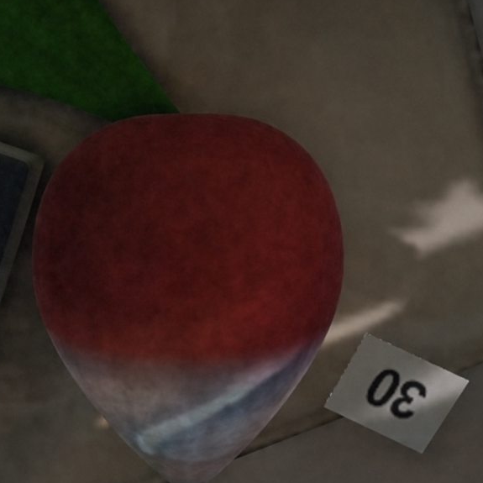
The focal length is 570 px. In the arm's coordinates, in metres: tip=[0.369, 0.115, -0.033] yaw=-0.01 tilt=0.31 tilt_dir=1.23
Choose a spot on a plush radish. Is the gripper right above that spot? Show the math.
Plush radish: at (181, 239)
Going straight down, the gripper lands at: (214, 417)
Offset right in the picture: about -0.007 m
Offset up in the picture: about 0.039 m
Picture right, in the arm's axes = (cos(yaw), sin(yaw)) = (cos(-0.01), sin(-0.01)) = (1.000, -0.010)
Picture up, in the arm's axes = (-sin(yaw), cos(yaw)) = (0.010, 1.000)
Move = offset right * picture right + offset up * picture up = -0.007 * (1.000, -0.010) + 0.039 * (0.010, 1.000) = (-0.007, 0.039) m
Target = tip + move = (0.369, 0.115) + (-0.007, 0.039) = (0.362, 0.154) m
Distance to move = sqrt((-0.007)^2 + 0.039^2) = 0.040 m
Lined up (within 0.02 m)? 0.040 >= 0.02, so no
